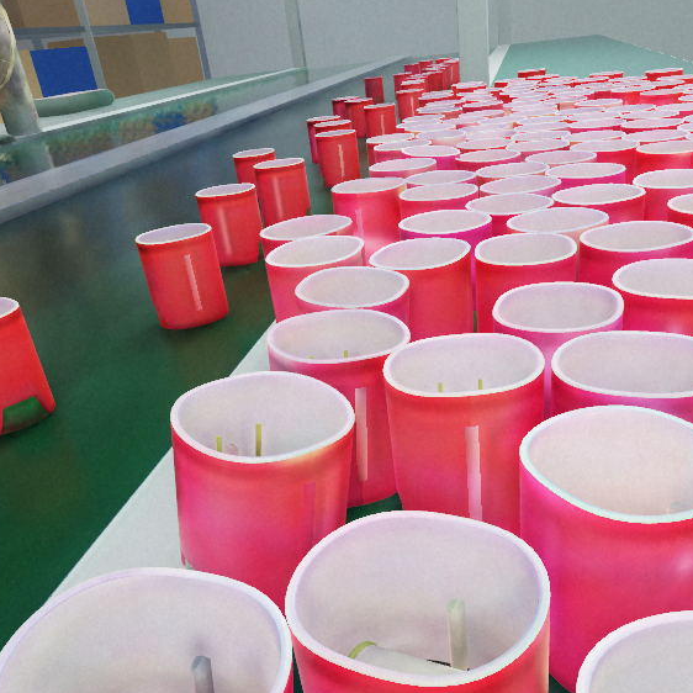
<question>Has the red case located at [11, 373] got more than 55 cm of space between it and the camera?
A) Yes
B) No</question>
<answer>B</answer>
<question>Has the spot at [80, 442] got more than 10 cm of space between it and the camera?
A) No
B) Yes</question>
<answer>B</answer>
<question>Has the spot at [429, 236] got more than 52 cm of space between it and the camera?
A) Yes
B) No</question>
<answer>B</answer>
